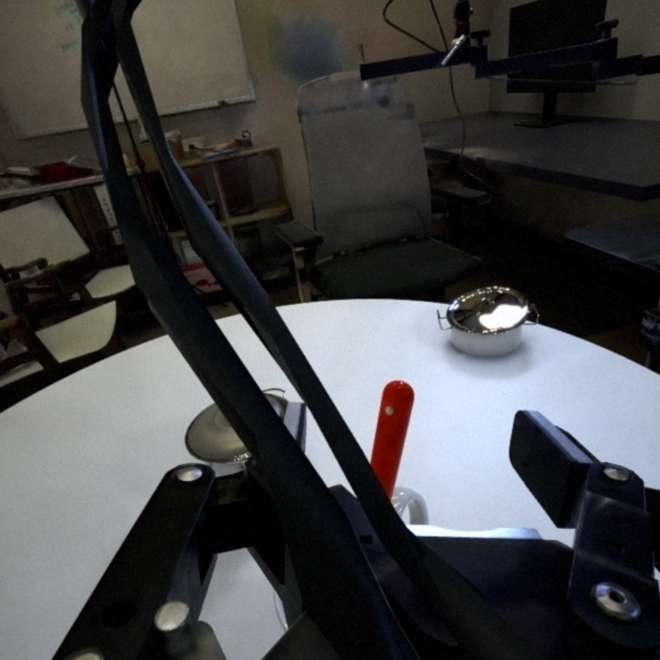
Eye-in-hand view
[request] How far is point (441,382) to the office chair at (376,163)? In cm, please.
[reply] approximately 113.7 centimeters
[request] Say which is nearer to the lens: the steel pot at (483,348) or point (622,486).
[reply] point (622,486)
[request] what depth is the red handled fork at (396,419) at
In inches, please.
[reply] approximately 9.5 inches
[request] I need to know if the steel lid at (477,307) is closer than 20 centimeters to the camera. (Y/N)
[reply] N
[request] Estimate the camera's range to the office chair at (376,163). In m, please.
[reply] approximately 1.494 meters
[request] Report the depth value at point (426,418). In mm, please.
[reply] approximately 483 millimeters
